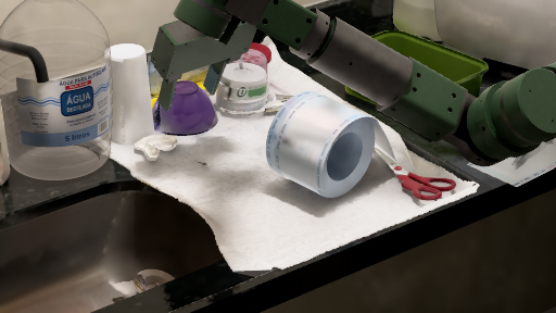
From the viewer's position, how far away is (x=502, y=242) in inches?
127.58

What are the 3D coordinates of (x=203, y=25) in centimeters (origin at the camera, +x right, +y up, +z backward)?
(-8.6, 15.1, -173.3)

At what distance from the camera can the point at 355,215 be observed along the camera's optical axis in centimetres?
214.3

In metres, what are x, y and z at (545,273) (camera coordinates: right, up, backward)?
(0.604, -0.263, -3.382)

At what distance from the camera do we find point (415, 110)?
1.821 metres

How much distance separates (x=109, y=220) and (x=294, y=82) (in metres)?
0.442

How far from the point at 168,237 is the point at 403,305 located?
96.0cm

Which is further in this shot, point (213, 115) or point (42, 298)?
point (213, 115)

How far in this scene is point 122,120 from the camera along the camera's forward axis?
2326mm

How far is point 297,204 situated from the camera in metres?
2.172

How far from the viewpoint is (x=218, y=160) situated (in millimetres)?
2299

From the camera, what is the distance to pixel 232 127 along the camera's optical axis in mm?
2401

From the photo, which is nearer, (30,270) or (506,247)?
(30,270)

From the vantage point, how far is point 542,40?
239.3 cm

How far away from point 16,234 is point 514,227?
1.394 m

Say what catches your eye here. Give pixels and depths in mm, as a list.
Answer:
- black faucet (36, 62): 1939 mm
- round container (254, 92): 2422 mm
- white blue pouch roll (308, 137): 2123 mm
- white plaster dental model (152, 144): 2324 mm

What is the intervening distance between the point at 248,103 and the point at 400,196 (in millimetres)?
354

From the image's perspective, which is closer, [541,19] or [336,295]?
[541,19]
